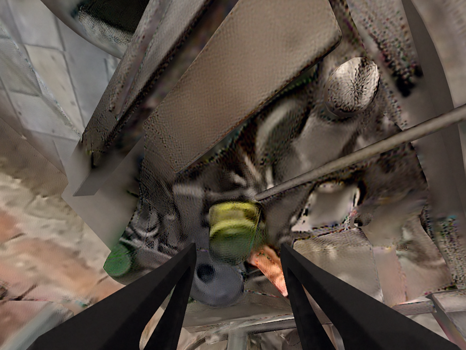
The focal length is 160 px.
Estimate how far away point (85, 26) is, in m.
0.200
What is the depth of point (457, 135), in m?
0.083
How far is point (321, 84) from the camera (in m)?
0.088
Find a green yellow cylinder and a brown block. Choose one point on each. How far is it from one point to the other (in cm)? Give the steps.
Green yellow cylinder: at (226, 248), depth: about 11.0 cm
Brown block: at (260, 49), depth: about 7.2 cm
Difference across the image: about 11.0 cm
Depth difference = 11.0 - 7.2 = 3.8 cm
Straight-line distance = sqrt(difference across the image^2 + depth difference^2) = sqrt(11.0^2 + 3.8^2) = 11.6 cm
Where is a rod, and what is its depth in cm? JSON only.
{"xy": [398, 141], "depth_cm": 7.1}
